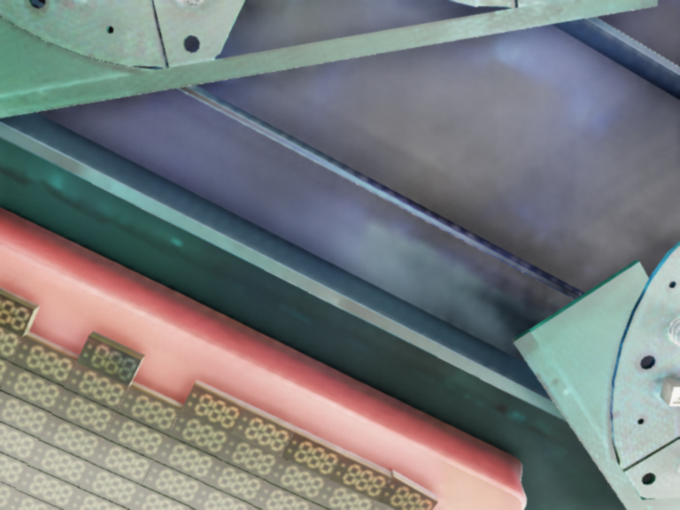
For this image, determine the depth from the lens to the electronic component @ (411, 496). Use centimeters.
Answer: 22.3 centimeters, roughly.
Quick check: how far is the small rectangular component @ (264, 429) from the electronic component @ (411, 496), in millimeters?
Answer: Around 57 millimeters, point to point.
